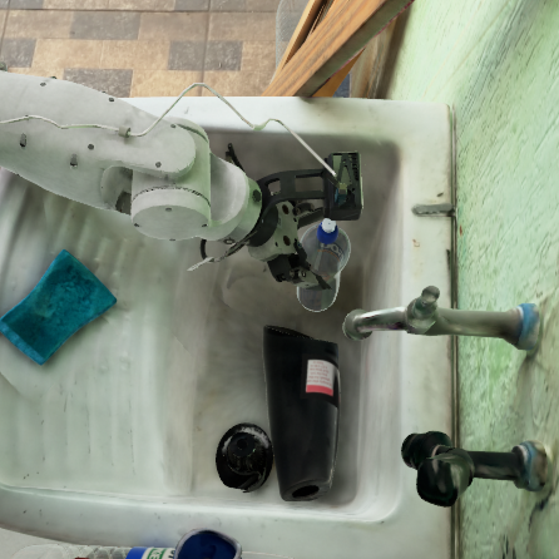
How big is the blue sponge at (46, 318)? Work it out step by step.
Actual size ≈ 11.6 cm
Edges: (17, 348), (92, 273)
Size in the image = √((92 - 17)² + (348 - 273)²) = 106 px
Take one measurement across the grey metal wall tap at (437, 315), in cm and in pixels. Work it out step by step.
Actual size ≈ 12.1 cm
Edges: (351, 310), (539, 321)
Size in the image = √((539 - 351)² + (321 - 310)²) = 188 px
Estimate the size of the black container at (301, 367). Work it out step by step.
Actual size ≈ 22.8 cm
Edges: (300, 332), (300, 501)
Size in the image = 501 - 332 = 169 px
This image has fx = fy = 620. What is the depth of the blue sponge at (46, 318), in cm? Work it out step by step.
Distance from the camera = focal length · actual size / size in the image = 620 · 11.6 / 106 = 67.8 cm
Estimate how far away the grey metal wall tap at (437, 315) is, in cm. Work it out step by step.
Distance from the camera = focal length · actual size / size in the image = 620 · 12.1 / 188 = 39.9 cm
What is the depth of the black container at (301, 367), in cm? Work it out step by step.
Distance from the camera = focal length · actual size / size in the image = 620 · 22.8 / 169 = 83.6 cm
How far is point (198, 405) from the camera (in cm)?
88.4
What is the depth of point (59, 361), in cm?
66.7
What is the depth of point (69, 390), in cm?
66.5
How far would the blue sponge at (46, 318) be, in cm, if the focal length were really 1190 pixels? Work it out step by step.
Distance from the camera = focal length · actual size / size in the image = 1190 · 11.6 / 106 = 130.2 cm
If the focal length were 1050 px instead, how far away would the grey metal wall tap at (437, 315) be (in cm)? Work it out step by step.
Distance from the camera = focal length · actual size / size in the image = 1050 · 12.1 / 188 = 67.6 cm
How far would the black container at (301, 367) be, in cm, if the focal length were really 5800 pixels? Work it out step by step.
Distance from the camera = focal length · actual size / size in the image = 5800 · 22.8 / 169 = 782.5 cm
